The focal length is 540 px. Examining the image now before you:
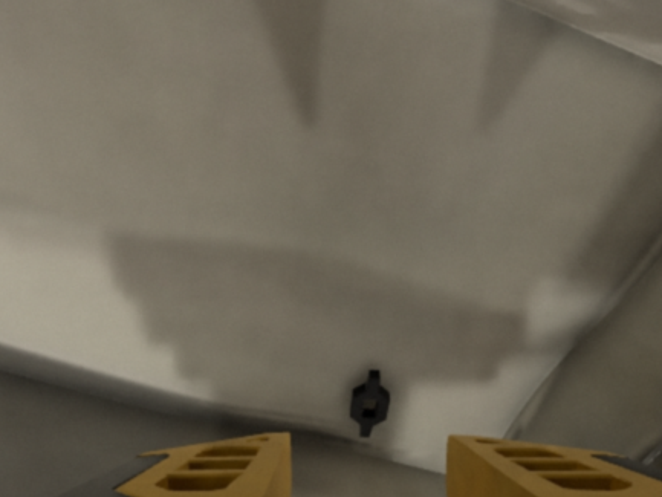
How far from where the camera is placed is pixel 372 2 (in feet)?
0.359

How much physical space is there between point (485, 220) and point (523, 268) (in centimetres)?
1.8

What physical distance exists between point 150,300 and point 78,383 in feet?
0.132

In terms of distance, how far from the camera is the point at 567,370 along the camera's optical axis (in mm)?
149

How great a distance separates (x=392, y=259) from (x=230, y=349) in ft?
0.177

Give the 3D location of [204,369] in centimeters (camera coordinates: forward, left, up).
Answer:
(15.8, 3.7, -3.5)

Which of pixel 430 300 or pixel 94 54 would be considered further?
pixel 430 300

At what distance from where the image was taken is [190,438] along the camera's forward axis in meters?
0.163

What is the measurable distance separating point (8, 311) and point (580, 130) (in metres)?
0.154

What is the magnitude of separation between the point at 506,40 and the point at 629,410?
0.089 metres

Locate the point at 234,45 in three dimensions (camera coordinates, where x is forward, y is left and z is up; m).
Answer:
(0.114, 0.020, 0.043)

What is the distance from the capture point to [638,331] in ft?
0.437

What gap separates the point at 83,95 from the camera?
120mm

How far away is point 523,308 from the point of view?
0.145 meters

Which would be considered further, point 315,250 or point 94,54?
point 315,250

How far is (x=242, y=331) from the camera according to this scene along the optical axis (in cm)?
15.1

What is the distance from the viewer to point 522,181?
12.7cm

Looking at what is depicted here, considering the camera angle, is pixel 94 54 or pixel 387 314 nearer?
pixel 94 54

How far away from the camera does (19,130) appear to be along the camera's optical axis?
0.124m

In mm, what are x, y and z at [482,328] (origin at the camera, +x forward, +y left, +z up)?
(148, -42, -22)

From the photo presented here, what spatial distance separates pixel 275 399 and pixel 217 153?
0.078 metres
